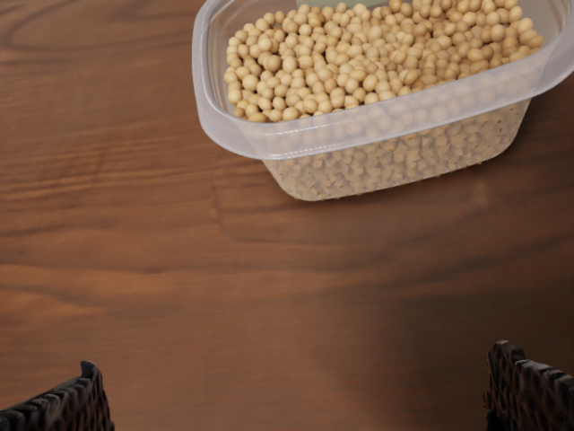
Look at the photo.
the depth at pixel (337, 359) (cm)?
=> About 22.1 centimeters from the camera.
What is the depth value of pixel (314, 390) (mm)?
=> Roughly 216 millimeters from the viewpoint.
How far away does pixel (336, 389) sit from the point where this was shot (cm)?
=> 21.4 centimeters from the camera.
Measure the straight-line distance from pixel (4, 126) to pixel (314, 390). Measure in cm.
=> Estimated: 28.6 centimeters.
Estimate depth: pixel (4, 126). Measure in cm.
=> I'd estimate 36.2 centimeters.
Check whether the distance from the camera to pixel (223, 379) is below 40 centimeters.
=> Yes.
